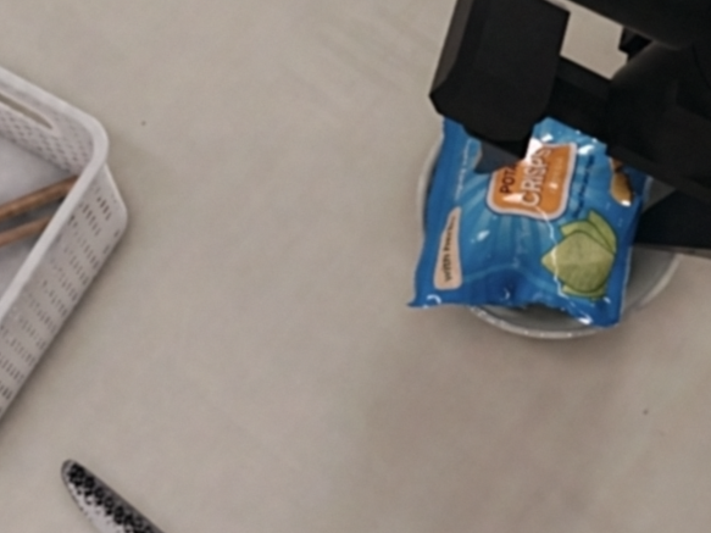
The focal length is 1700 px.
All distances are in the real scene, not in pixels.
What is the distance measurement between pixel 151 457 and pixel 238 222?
0.125m

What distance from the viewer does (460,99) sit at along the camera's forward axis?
0.650 meters

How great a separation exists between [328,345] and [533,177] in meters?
0.146

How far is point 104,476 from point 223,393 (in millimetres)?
69

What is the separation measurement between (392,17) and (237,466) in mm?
248

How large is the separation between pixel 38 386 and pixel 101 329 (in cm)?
4.1

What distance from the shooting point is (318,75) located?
88.3cm

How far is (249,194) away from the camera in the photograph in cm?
86.5

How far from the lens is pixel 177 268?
857 mm

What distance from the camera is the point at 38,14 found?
0.912 m

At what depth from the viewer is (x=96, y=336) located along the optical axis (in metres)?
0.850

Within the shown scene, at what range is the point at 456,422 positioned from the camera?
817 millimetres

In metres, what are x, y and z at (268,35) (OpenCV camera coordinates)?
(-0.046, -0.122, 0.893)

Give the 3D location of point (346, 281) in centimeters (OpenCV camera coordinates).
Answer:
(-0.4, 0.7, 84.5)

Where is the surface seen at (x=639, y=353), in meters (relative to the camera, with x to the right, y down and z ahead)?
(0.136, 0.041, 0.818)

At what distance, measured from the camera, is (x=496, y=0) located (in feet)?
2.158

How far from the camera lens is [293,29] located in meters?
0.893
